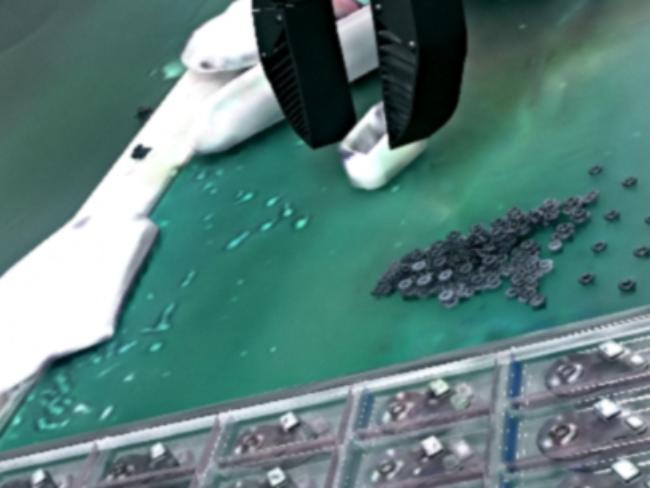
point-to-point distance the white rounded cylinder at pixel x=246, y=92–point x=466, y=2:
13.7 centimetres.
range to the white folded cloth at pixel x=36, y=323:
56.3 centimetres.
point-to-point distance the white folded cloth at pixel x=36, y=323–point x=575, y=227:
23.4 centimetres.
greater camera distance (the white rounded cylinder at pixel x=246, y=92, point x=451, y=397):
The white rounded cylinder at pixel x=246, y=92.
